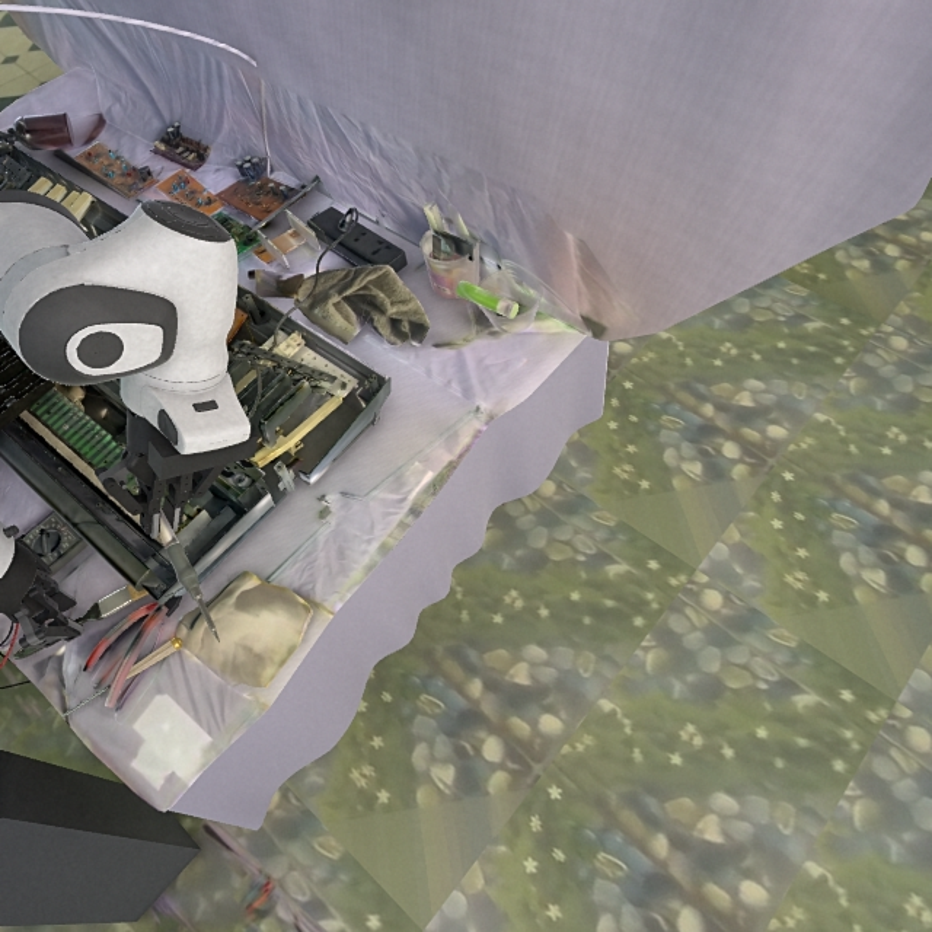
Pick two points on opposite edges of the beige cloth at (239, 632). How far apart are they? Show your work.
Actual size: about 11.5 cm
Endpoints: (211, 669), (278, 585)
Size in pixels = sqrt((278 - 211)^2 + (669 - 585)^2) = 107 px
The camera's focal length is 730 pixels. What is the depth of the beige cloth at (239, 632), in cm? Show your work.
Distance from the camera = focal length * actual size / size in pixels = 730 * 11.5 / 107 = 78.5 cm
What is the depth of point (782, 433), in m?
1.582
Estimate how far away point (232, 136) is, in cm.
126.6
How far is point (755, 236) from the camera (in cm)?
69.3
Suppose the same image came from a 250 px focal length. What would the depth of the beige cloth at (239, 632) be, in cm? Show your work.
Distance from the camera = focal length * actual size / size in pixels = 250 * 11.5 / 107 = 26.9 cm
